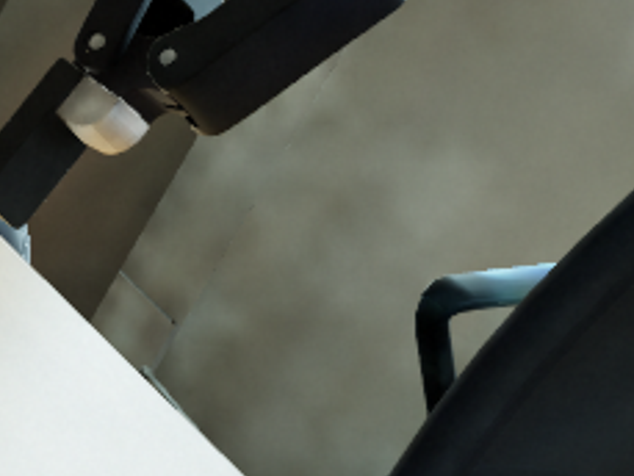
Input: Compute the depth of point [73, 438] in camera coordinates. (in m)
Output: Around 1.51m.
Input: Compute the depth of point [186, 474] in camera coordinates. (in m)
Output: Around 1.54m.
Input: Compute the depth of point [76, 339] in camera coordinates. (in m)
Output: Around 1.61m.
